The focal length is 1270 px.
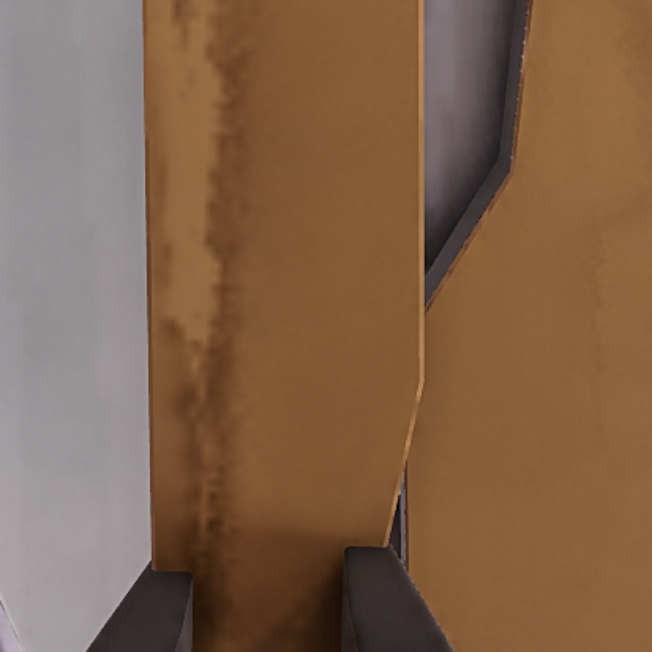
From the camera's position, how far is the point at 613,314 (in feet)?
0.501

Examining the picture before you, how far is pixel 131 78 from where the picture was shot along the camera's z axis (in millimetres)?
157

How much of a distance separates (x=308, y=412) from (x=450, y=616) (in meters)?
0.074

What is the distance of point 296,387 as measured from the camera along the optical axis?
3.92 inches

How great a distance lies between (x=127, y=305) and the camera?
16.7 centimetres

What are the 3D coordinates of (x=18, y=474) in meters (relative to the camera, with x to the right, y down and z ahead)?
(-0.042, 0.020, 0.175)

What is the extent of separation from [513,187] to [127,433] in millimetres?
63

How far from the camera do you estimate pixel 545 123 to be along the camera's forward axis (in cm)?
14.6

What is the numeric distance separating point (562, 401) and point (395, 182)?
0.069 m

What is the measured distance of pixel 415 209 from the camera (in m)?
0.095

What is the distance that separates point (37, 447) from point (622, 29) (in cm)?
9.4

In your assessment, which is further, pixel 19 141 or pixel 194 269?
pixel 19 141

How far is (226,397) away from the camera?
0.100 meters

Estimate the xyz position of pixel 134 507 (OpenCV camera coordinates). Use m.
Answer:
(-0.026, 0.025, 0.177)

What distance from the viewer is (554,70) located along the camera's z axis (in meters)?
0.144

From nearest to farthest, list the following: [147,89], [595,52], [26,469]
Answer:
[147,89], [595,52], [26,469]

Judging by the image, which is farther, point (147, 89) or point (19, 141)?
point (19, 141)

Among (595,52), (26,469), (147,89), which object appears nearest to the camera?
(147,89)

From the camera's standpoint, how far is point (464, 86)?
0.517 feet

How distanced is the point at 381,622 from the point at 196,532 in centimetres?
2.0

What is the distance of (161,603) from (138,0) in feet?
0.272

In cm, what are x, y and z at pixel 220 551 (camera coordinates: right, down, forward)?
(-0.9, 1.8, 10.4)
